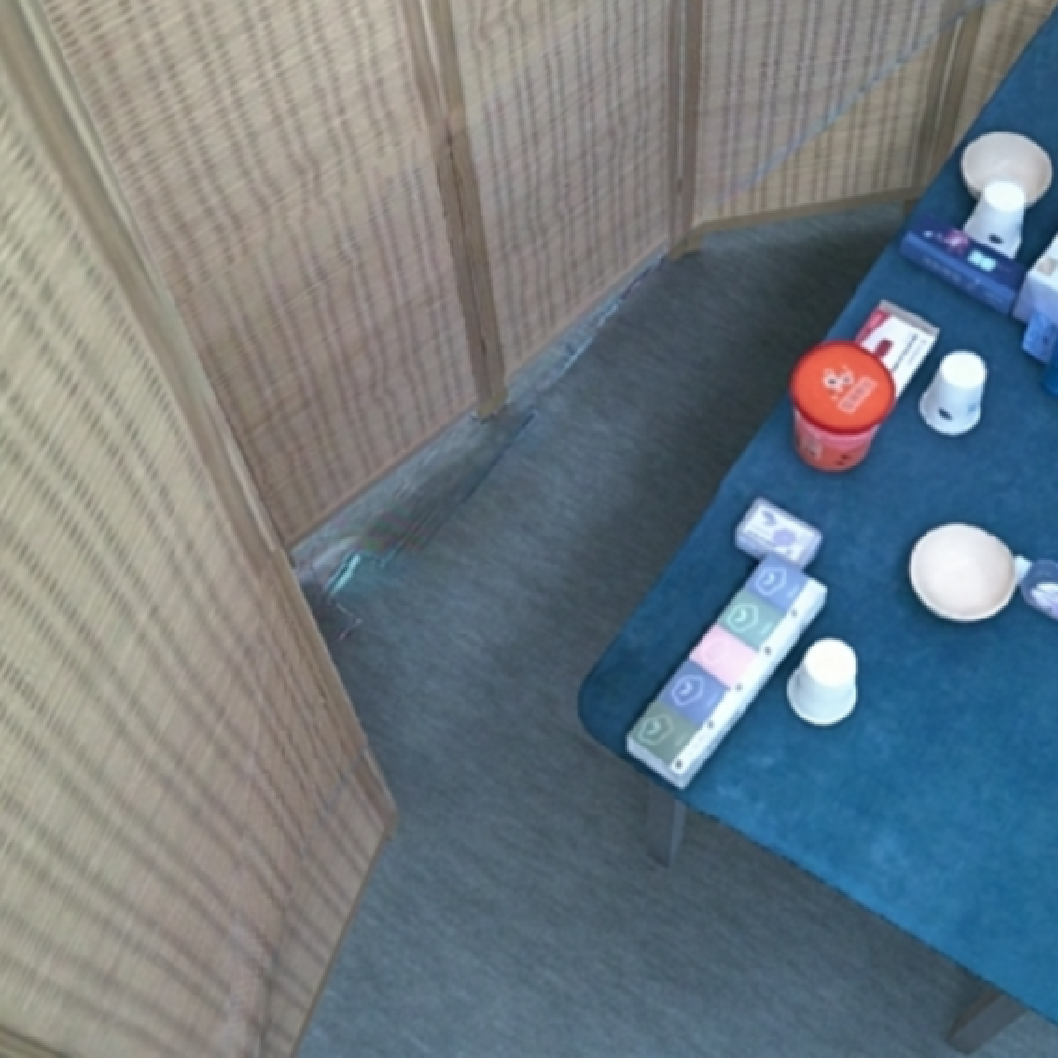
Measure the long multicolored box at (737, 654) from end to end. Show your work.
Actual size ≈ 28.2 cm
Endpoints: (651, 767), (802, 571)
Size in the image = sqrt((802 - 651)^2 + (767 - 571)^2) = 247 px
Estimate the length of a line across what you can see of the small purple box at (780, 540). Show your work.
Actual size ≈ 9.4 cm
Endpoints: (742, 518), (813, 559)
Size in the image = sqrt((813 - 742)^2 + (559 - 518)^2) = 82 px
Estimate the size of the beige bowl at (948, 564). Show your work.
Actual size ≈ 11.9 cm
Endpoints: (910, 572), (1016, 572)
Size in the image = 1016 - 910 = 106 px
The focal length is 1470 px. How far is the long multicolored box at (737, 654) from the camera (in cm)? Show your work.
Distance = focal length * actual size / size in the image = 1470 * 28.2 / 247 = 167.8 cm
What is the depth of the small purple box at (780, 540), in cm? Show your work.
Distance = focal length * actual size / size in the image = 1470 * 9.4 / 82 = 168.5 cm
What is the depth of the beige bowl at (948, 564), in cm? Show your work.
Distance = focal length * actual size / size in the image = 1470 * 11.9 / 106 = 165.0 cm
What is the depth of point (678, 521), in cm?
259.9
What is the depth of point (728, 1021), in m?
2.20
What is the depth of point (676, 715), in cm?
157.7
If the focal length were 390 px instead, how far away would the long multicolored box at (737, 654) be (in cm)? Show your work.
Distance = focal length * actual size / size in the image = 390 * 28.2 / 247 = 44.5 cm
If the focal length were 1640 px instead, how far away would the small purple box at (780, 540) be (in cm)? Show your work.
Distance = focal length * actual size / size in the image = 1640 * 9.4 / 82 = 188.0 cm
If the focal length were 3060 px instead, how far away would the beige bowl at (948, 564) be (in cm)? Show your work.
Distance = focal length * actual size / size in the image = 3060 * 11.9 / 106 = 343.5 cm
